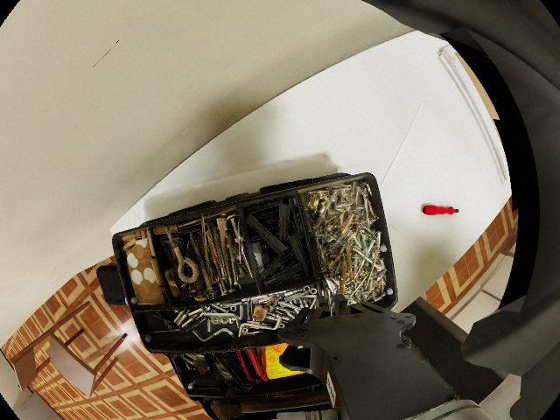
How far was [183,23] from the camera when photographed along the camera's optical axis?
0.126 metres

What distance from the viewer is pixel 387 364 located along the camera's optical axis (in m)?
0.081

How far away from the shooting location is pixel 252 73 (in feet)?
0.926

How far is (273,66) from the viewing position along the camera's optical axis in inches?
11.69

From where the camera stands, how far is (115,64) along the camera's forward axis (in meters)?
0.117

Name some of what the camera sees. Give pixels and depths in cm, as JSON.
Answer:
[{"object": "chair", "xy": [68, 360], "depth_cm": 72.1}]

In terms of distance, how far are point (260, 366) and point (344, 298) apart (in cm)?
16.6

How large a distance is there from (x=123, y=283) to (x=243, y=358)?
7.17 inches

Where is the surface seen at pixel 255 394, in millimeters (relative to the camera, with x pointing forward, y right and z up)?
(247, -33, -255)

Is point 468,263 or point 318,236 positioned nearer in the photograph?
point 318,236

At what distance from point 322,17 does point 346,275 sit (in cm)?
31.7

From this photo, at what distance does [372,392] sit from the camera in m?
0.065

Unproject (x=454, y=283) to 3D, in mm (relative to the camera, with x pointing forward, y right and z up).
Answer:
(1259, 1248, -522)

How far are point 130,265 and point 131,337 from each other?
152.3cm

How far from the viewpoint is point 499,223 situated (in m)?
1.236

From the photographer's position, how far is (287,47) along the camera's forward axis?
10.35 inches

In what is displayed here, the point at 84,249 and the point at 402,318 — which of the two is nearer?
the point at 402,318

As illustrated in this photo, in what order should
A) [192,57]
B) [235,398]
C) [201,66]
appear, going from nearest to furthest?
[192,57] < [201,66] < [235,398]
